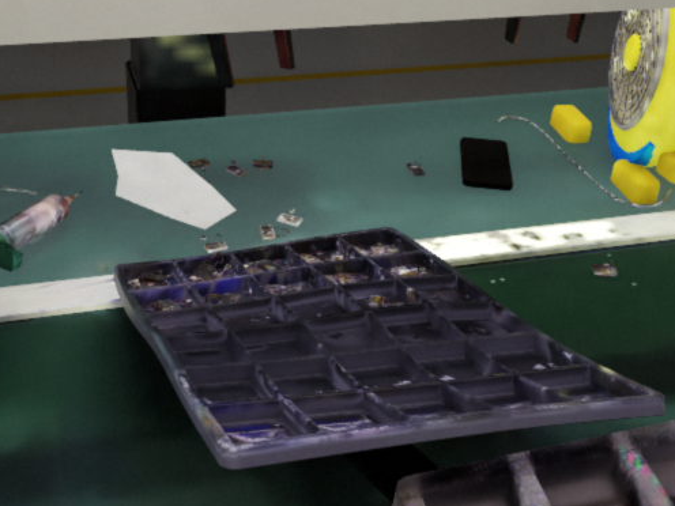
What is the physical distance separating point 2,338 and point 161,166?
0.448m

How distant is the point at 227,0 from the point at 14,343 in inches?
24.40

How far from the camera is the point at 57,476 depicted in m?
0.914

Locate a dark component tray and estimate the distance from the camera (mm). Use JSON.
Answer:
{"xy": [256, 412], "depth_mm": 779}

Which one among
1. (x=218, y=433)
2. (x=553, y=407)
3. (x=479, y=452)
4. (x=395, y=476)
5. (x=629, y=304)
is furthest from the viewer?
(x=629, y=304)

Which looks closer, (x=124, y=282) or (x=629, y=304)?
(x=124, y=282)

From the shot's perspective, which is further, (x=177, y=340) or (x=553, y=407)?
(x=177, y=340)

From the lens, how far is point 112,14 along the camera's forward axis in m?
0.574

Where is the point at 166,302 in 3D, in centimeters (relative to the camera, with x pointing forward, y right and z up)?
(104.1, -18.3, -5.3)

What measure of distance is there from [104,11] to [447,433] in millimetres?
390

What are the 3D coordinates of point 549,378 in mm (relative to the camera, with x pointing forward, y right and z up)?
(877, 185, -110)

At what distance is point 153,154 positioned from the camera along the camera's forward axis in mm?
1483

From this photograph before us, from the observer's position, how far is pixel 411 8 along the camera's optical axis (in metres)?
0.637

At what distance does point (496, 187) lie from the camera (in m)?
1.466

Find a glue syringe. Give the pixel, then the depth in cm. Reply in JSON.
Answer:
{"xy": [42, 221], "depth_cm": 124.7}

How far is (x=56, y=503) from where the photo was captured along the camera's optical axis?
0.886 m

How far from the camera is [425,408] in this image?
823 mm

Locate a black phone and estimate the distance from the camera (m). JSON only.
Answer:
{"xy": [482, 154], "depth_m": 1.546}

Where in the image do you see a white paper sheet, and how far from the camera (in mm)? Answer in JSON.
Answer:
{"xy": [178, 195], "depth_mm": 1381}

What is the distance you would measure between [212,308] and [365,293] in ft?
0.558

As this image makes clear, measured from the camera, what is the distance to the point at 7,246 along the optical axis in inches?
46.43
